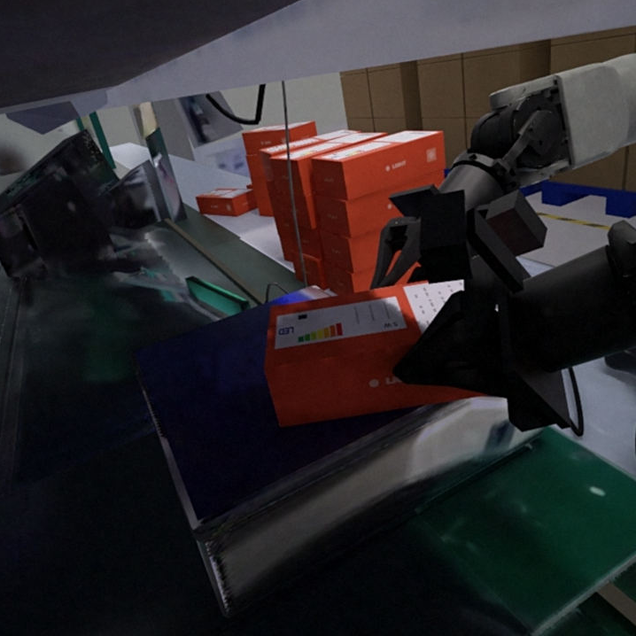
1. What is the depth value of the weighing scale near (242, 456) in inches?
about 14.3 in
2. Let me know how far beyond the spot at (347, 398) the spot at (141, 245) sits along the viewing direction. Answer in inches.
about 44.9 in
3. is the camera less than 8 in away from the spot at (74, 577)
no
